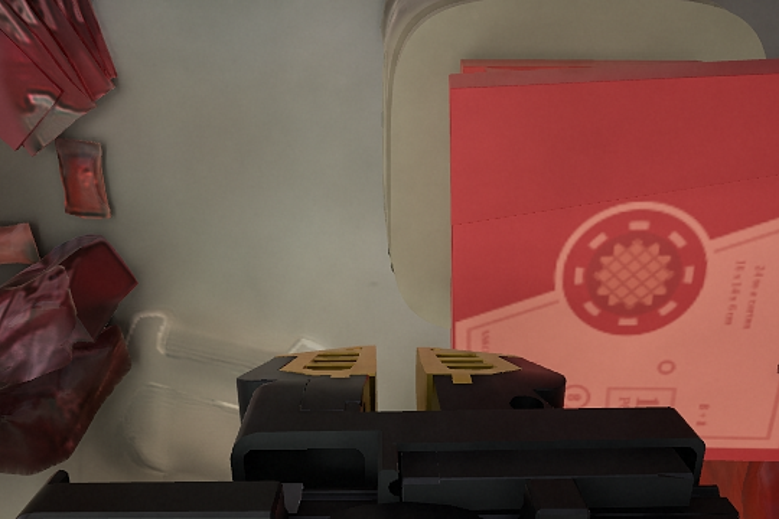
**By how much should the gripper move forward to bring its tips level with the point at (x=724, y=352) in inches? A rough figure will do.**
Around 2 inches.

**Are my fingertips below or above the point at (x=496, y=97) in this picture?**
The fingertips appear below the point at (x=496, y=97) in the picture.

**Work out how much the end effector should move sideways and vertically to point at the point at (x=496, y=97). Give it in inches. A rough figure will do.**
Right 1 inch, up 3 inches.

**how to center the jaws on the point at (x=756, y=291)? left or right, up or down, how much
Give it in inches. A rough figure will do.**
Right 5 inches, up 0 inches.

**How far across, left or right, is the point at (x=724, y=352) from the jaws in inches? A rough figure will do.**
Right 5 inches.

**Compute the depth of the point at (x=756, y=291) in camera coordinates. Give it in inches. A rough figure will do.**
Around 9 inches.

